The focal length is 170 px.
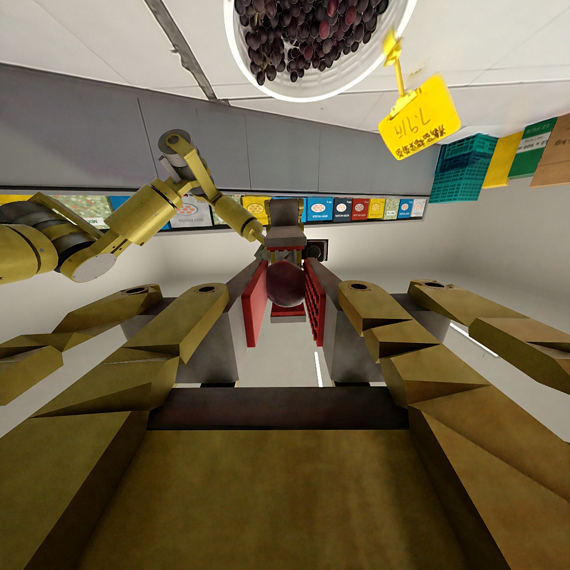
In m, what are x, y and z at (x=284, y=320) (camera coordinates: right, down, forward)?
(-0.001, 0.023, 0.108)

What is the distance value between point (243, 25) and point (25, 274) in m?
0.75

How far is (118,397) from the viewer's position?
0.059ft

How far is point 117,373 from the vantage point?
2.0 centimetres

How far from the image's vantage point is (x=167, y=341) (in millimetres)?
25

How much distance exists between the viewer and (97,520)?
0.49 inches

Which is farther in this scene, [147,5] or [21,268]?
[147,5]

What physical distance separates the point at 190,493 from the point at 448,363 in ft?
0.10

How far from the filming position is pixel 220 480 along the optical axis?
0.58 inches

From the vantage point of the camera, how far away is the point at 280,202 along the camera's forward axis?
0.14m

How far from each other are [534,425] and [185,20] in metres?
1.94

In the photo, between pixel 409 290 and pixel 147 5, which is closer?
pixel 409 290

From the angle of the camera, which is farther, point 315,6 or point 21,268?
point 315,6

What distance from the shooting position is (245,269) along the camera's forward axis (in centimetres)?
8.2

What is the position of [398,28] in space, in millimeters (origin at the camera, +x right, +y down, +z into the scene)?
(281, -634, 414)

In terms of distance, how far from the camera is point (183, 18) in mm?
972

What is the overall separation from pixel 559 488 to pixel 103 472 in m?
0.03
